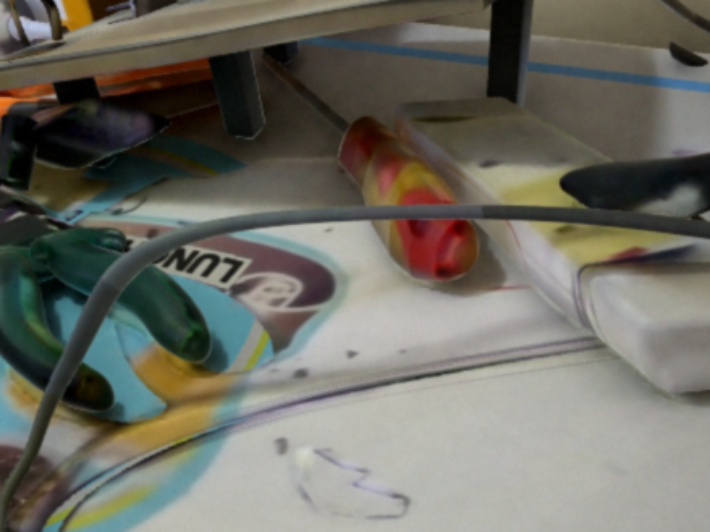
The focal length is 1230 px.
Q: Who is nearer to the camera, the spot at (186,353) or the spot at (350,126)?
A) the spot at (186,353)
B) the spot at (350,126)
A: A) the spot at (186,353)
Q: What distance is the spot at (33,448) from the camera at?
A) 68.8 centimeters
B) 37.9 centimeters
A: B) 37.9 centimeters
Q: Is the spot at (655,244) more than 93 centimeters from where the picture was taken?
A) Yes
B) No
A: B) No
Q: how far away is the spot at (277,39) from the camera in this shot
A) 43.4 centimeters
B) 66.1 centimeters
A: A) 43.4 centimeters
Q: At what distance from the camera does the spot at (477,152) appear?
A) 46.4 centimeters
B) 78.9 centimeters
C) 16.1 centimeters
D) 27.3 centimeters
A: A) 46.4 centimeters
Q: Camera-to-spot at (466,240) range?
A) 20.3 centimeters
B) 43.2 centimeters
A: B) 43.2 centimeters
